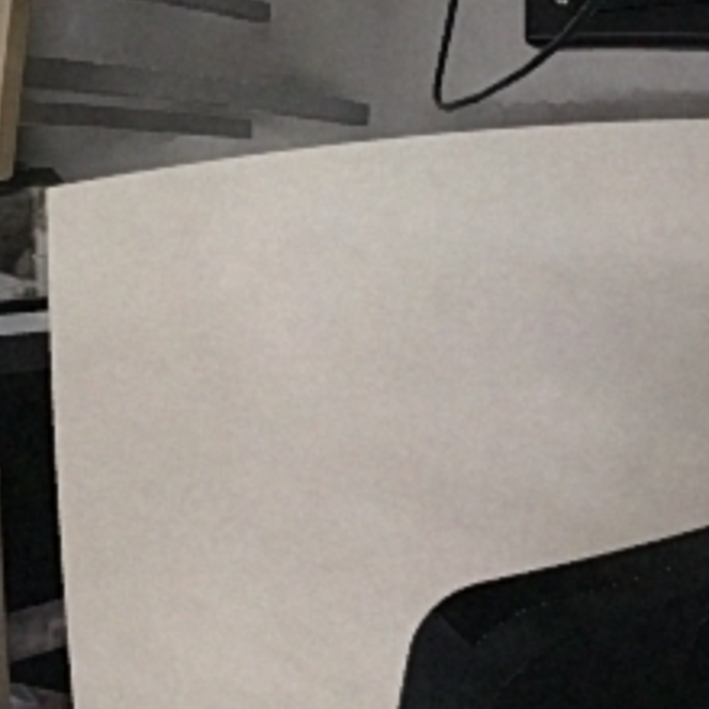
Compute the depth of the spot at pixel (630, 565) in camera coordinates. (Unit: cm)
Roughly 13.1 centimetres.
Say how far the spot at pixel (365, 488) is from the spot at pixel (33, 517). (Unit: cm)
I get 129.4 centimetres.
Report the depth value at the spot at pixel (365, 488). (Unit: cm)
I'd say 42.0 centimetres.
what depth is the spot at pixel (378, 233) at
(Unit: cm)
I'd say 39.6 centimetres.
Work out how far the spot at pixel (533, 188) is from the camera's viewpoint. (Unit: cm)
About 33.5 centimetres from the camera.
